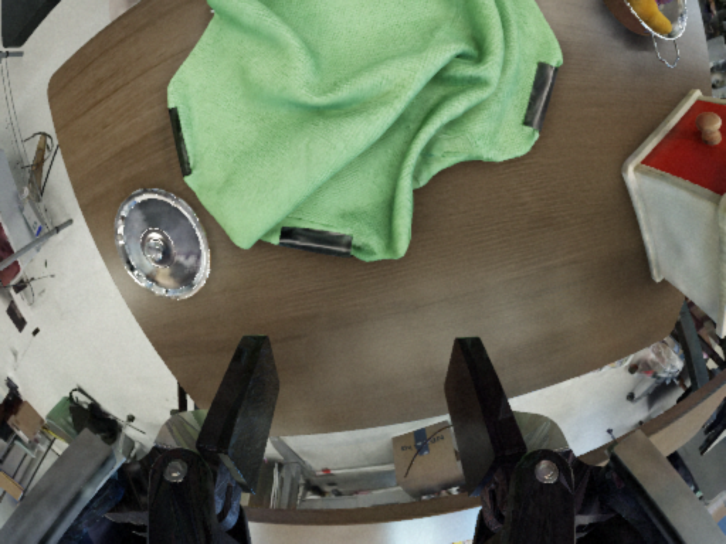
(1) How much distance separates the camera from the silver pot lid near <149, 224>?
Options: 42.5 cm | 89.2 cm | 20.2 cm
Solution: 20.2 cm
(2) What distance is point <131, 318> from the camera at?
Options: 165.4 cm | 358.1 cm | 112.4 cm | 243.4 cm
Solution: 112.4 cm
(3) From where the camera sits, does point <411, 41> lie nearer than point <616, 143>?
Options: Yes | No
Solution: Yes
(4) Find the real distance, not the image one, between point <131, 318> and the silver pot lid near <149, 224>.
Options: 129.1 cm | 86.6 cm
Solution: 129.1 cm
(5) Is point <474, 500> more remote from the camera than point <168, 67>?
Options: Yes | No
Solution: Yes
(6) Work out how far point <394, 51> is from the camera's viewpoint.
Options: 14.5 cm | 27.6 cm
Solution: 14.5 cm
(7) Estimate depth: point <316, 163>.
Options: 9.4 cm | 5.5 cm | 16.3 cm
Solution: 16.3 cm
